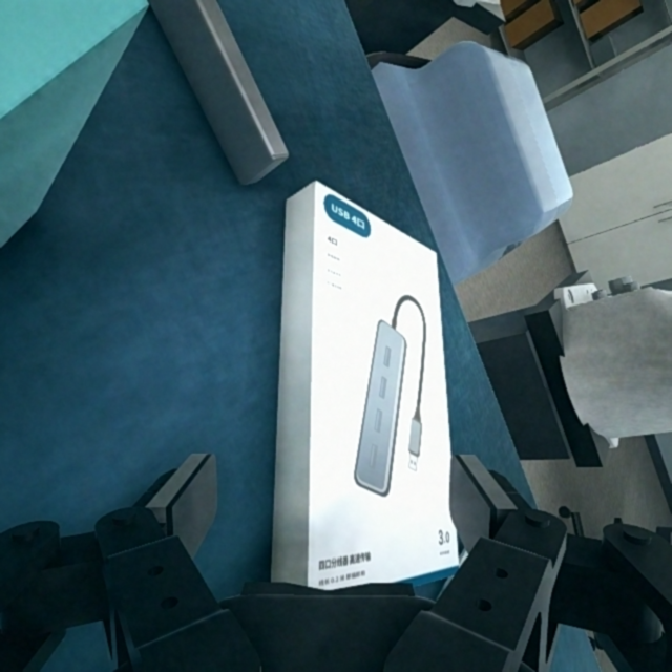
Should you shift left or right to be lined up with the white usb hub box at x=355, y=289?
right
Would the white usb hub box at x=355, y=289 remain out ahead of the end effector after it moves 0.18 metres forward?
no
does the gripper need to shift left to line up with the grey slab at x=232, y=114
yes
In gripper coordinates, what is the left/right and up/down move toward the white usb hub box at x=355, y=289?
0.010 metres to the right / 0.061 metres up
